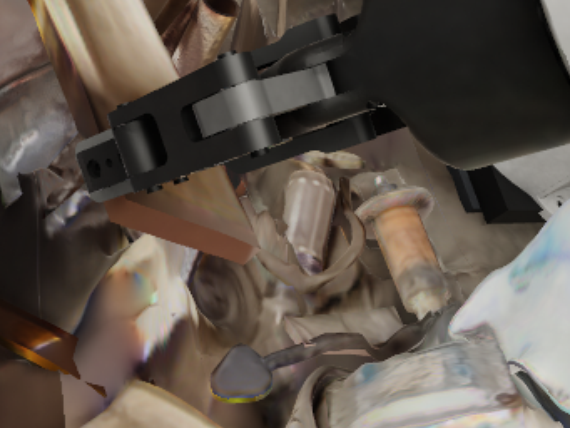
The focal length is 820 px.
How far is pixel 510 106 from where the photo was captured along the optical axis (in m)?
0.200

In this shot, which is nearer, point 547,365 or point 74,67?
point 74,67

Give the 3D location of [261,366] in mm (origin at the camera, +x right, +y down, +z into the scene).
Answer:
(-14, 91, 492)

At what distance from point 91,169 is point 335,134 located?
3.42 inches

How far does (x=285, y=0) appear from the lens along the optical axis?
725mm

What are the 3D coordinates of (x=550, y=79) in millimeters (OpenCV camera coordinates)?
(63, -32, 191)

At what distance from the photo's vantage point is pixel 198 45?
1.701 feet

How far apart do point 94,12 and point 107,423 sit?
0.779 ft

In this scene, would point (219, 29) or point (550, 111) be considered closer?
point (550, 111)

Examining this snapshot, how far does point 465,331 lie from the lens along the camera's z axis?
0.539 metres

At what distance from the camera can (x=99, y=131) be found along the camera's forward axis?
290mm

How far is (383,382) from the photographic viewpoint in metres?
0.491

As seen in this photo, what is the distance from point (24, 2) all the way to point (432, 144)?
1.181 feet

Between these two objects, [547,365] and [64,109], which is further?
[64,109]

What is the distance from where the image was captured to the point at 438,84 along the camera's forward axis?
0.204 metres

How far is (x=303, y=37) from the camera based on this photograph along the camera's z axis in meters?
0.241

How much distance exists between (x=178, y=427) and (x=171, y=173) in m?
0.277
